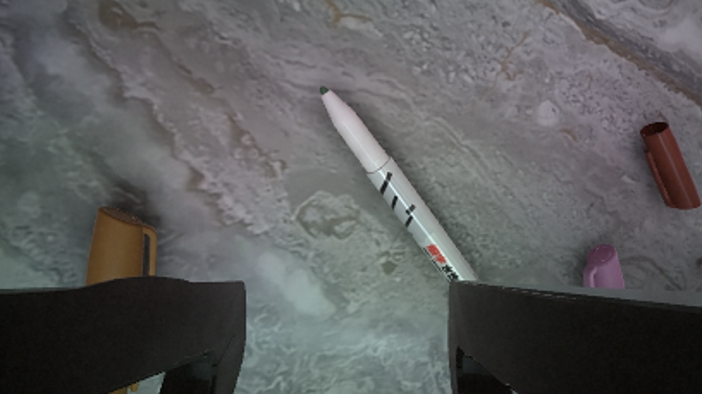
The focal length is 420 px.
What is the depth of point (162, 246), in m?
0.129
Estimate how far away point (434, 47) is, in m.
0.149
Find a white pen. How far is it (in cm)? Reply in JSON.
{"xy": [412, 219], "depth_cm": 14.2}
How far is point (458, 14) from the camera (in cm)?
15.0
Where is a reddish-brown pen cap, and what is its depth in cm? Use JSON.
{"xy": [663, 147], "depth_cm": 17.3}
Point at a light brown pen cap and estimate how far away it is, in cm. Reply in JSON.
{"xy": [126, 243], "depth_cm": 11.4}
